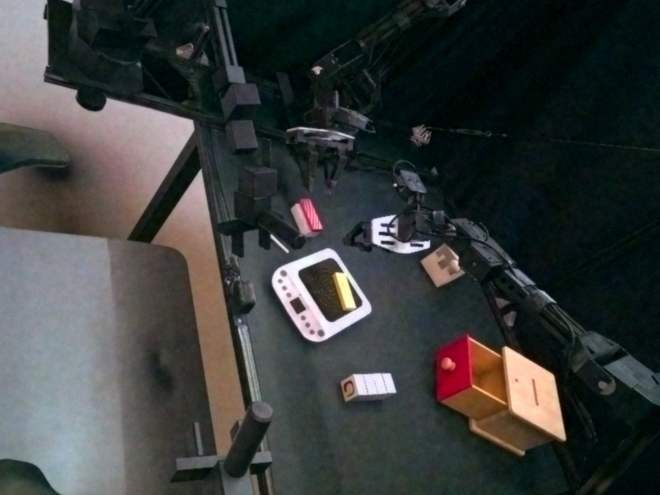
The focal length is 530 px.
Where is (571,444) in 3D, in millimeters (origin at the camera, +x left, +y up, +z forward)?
(-533, -437, 1204)

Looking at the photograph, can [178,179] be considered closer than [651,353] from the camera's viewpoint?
No

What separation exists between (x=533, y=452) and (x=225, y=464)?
882mm

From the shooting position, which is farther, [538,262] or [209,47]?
[538,262]

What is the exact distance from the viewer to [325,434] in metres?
0.864

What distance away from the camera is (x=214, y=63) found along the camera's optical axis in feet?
3.917

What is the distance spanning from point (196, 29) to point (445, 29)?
598 millimetres

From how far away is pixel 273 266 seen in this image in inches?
39.08

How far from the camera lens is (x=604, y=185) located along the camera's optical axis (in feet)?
3.943

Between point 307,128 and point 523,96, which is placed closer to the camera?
point 307,128

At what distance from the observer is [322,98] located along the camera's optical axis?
3.361 ft

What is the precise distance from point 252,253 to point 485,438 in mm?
598

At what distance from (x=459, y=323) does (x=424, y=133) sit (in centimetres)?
62.5

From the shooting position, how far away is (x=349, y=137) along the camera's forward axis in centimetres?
107.5

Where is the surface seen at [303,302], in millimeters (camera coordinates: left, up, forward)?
(49, -98, 946)

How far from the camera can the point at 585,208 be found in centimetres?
122.8

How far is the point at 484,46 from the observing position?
1.393 meters
